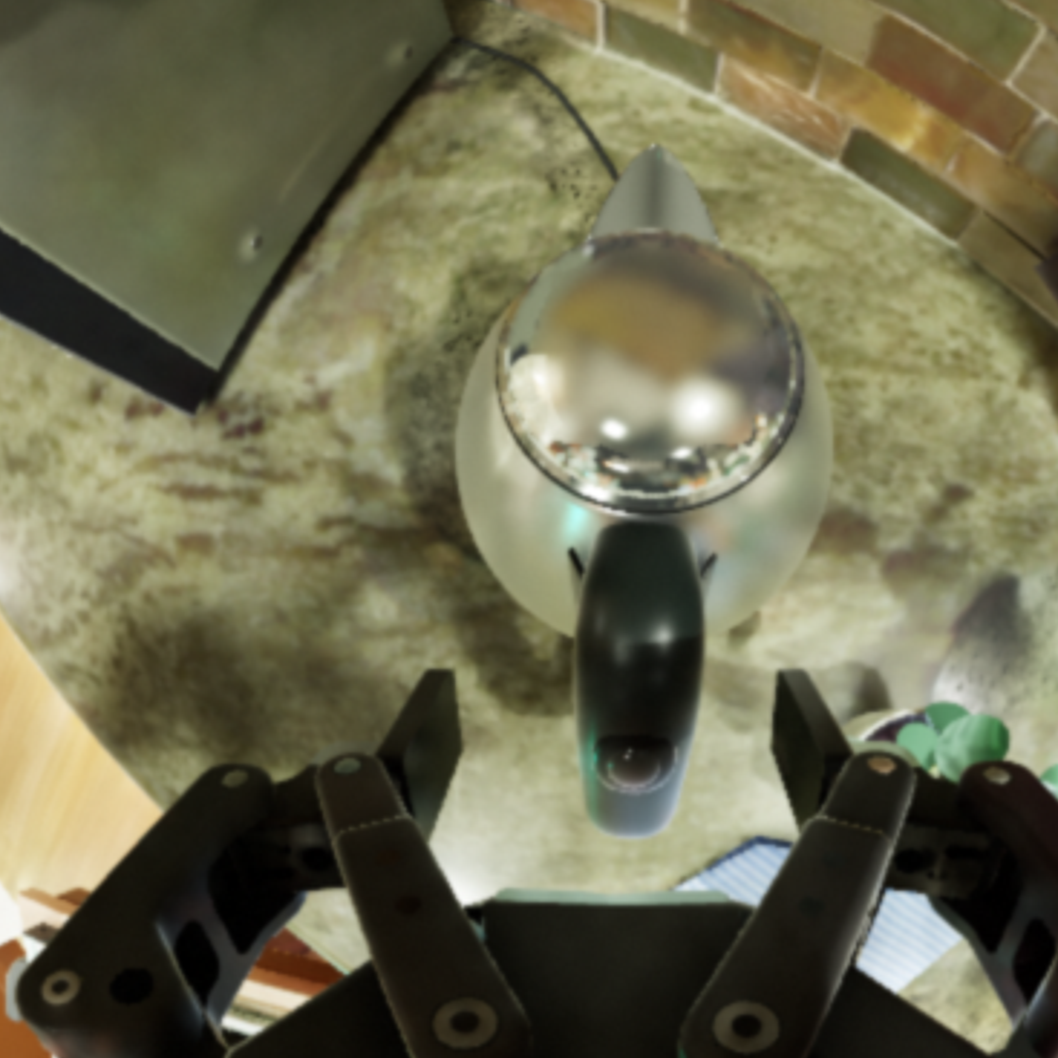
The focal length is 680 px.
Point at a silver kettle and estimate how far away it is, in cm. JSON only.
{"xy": [696, 508], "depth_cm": 16.9}
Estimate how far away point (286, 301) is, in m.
0.40
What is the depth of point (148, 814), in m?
1.28
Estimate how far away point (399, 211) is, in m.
0.41
